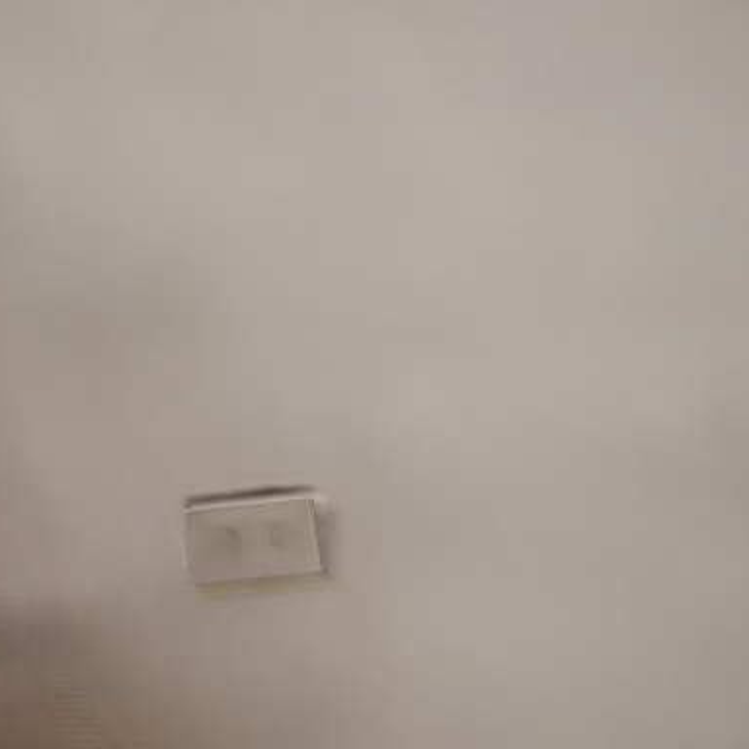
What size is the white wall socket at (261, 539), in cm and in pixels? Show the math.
Actual size: about 11.8 cm
Opposite edges: (181, 547), (317, 534)
Apparent size = sqrt((317 - 181)^2 + (547 - 534)^2) = 137 px
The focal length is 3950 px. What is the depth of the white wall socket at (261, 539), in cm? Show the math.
Distance from the camera = focal length * actual size / apparent size = 3950 * 11.8 / 137 = 340.2 cm
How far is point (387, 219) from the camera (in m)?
3.310
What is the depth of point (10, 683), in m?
3.467
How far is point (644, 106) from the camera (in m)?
3.272
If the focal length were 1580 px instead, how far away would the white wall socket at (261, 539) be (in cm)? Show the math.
Distance from the camera = focal length * actual size / apparent size = 1580 * 11.8 / 137 = 136.1 cm
